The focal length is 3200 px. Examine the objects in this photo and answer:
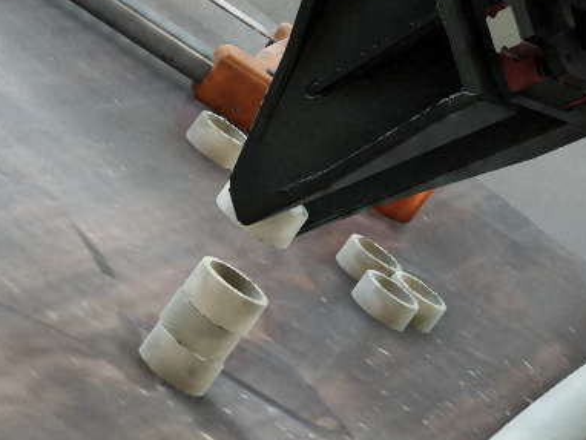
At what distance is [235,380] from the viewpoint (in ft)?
2.926

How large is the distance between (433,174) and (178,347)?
101mm

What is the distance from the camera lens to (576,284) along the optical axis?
131.2cm

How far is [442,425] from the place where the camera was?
990 millimetres

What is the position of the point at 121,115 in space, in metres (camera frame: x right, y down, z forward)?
(-0.057, -0.035, 1.072)

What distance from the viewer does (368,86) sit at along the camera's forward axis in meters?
0.763

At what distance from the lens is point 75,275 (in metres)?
0.883

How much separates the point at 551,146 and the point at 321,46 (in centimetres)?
6.3

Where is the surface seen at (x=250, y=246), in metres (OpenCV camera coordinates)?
(-0.014, 0.008, 1.031)

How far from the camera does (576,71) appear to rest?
2.414 feet

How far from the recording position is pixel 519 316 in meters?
1.192

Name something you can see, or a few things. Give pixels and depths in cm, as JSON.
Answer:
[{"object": "pipe ring", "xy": [375, 292], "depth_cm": 104.8}, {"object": "orange handled hacksaw", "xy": [240, 98], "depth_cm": 116.3}]

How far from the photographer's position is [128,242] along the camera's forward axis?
0.943 m

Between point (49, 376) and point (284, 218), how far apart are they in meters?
0.072

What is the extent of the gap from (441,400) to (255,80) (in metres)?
0.192
